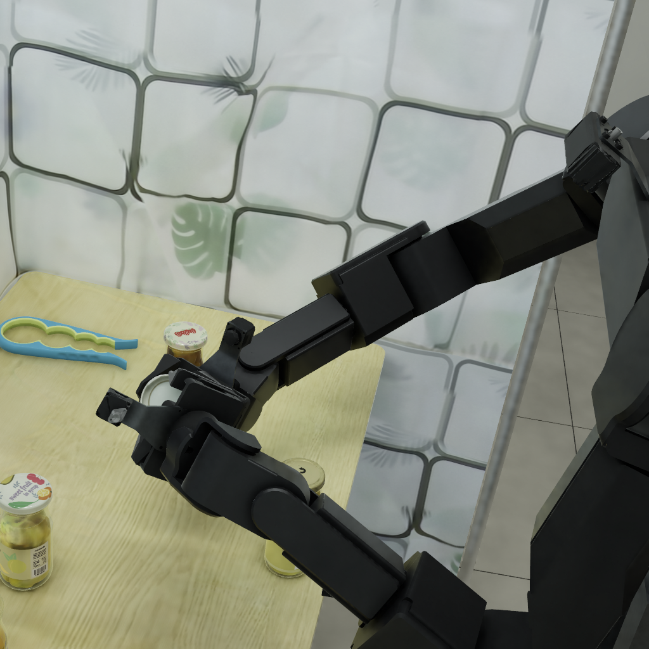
Query: Estimate the distance from the camera to the surface at 284,429. Measure in metres. Number only.
Result: 1.54
Query: Along the optical axis, what's the offset from the surface at 115,630 to the surface at 56,324 (metres)? Number only.
Result: 0.45
Query: I wonder if the surface at 384,570 is further away from the camera than the surface at 163,513. Write 1 for yes and 0 for no.
Result: 0
Query: depth of the surface at 88,611
Measure in metres. Number only.
Result: 1.22
